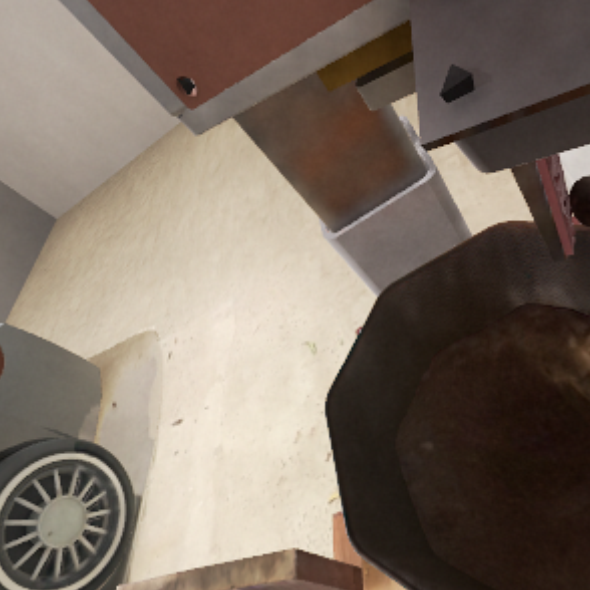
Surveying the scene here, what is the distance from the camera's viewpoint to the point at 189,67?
0.313ft

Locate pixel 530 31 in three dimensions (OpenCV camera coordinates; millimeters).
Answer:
(27, -29, 49)

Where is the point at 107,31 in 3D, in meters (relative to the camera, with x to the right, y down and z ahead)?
(-0.035, -0.051, 0.094)

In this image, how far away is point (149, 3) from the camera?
0.086m

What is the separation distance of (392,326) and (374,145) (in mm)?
239

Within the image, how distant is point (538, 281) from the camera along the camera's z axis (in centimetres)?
24.0

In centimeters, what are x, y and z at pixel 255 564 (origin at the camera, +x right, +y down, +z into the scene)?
(-2.6, 22.1, 35.1)

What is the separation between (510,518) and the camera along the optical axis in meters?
0.217

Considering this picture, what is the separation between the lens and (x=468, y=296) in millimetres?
254

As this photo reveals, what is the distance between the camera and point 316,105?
40.2cm

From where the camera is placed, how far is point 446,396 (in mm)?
263

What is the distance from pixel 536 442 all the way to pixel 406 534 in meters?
0.102

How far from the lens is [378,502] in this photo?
0.703ft

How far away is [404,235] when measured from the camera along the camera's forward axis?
1.647 feet
